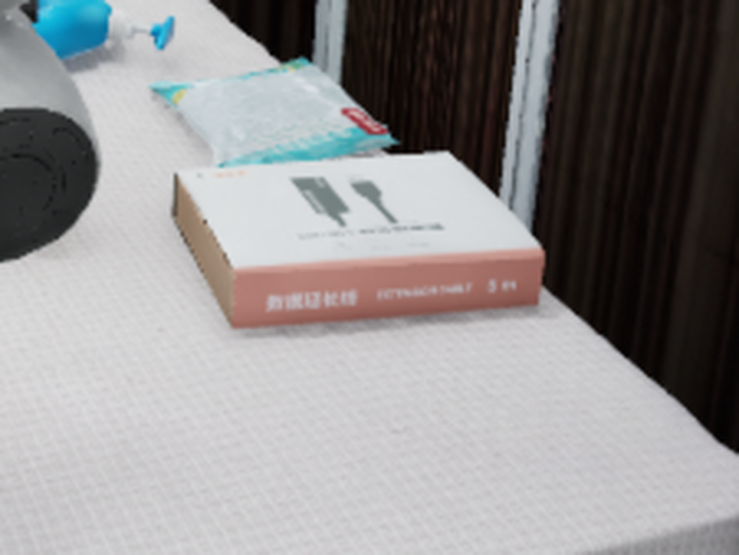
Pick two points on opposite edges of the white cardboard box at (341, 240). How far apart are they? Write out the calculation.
Actual size ~ 23.0 cm
Edges: (191, 250), (525, 228)
Apparent size = sqrt((525 - 191)**2 + (250 - 228)**2) = 335 px
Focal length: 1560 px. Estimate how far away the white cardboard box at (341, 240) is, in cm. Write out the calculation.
Depth = focal length * actual size / apparent size = 1560 * 23.0 / 335 = 107.1 cm
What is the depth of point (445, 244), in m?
1.04
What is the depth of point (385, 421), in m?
0.91
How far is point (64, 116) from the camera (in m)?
0.58
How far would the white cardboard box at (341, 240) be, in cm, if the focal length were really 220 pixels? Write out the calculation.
Depth = focal length * actual size / apparent size = 220 * 23.0 / 335 = 15.1 cm
